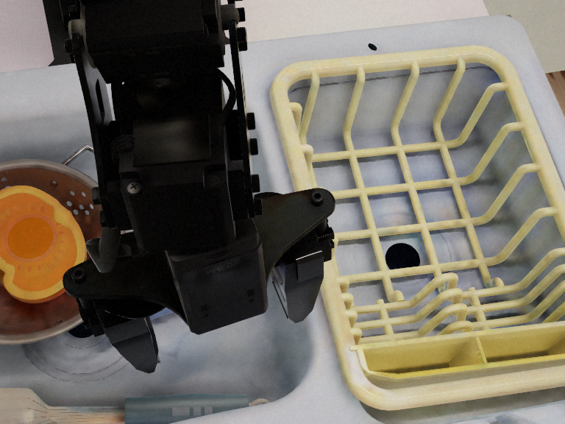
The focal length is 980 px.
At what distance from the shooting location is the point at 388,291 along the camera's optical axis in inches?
19.82

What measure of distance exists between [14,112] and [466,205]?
247 millimetres

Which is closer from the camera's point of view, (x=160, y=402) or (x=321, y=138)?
(x=160, y=402)

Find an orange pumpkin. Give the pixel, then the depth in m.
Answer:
(16, 241), 0.467 m

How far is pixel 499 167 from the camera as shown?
21.69 inches

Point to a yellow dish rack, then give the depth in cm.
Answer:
[456, 372], 42.9 cm

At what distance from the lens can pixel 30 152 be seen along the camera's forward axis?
50.9 centimetres

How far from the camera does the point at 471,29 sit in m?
0.539

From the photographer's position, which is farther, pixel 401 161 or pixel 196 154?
pixel 401 161

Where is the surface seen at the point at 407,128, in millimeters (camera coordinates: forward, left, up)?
(562, -72, 48)

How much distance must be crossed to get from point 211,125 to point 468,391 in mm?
205

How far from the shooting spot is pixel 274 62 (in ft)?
1.687

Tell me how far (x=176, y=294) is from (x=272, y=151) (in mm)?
161

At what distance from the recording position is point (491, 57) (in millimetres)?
523

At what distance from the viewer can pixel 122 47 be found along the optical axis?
0.825ft

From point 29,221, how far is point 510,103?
253mm

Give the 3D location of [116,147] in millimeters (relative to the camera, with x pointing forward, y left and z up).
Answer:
(276, 47, 18)

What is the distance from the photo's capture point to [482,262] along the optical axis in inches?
20.44

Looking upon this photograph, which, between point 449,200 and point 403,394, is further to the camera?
point 449,200
